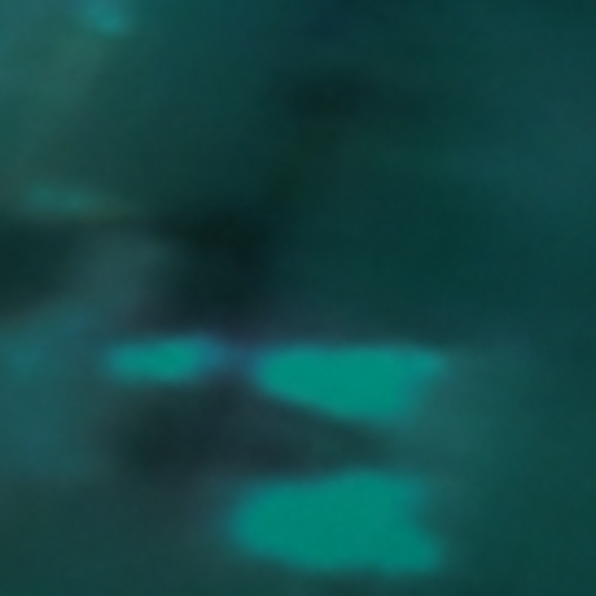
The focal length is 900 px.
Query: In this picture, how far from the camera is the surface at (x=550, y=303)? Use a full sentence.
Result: Along the camera's viewing axis, the surface at (x=550, y=303) is 21 centimetres out.
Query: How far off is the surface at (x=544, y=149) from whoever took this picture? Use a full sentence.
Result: The z-distance from the camera to the surface at (x=544, y=149) is 24 centimetres.
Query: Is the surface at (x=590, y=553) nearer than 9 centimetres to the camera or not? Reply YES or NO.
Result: NO
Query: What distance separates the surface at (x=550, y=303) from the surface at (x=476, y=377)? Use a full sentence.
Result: The direct distance between the surface at (x=550, y=303) and the surface at (x=476, y=377) works out to 3 centimetres.
